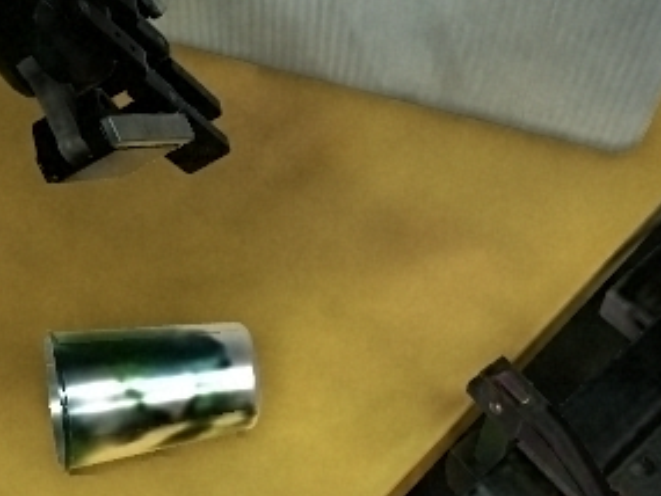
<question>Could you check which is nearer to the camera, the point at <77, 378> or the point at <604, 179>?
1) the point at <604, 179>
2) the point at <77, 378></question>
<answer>2)</answer>
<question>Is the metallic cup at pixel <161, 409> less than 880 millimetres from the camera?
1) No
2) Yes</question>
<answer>2)</answer>
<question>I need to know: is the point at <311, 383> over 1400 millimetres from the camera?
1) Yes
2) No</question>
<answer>2)</answer>
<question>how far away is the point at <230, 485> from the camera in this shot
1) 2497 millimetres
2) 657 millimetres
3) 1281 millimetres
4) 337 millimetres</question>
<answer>2)</answer>
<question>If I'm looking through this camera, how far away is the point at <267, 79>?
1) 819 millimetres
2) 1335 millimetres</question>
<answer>1)</answer>
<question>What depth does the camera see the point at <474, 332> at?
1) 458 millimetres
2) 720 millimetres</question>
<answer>2)</answer>
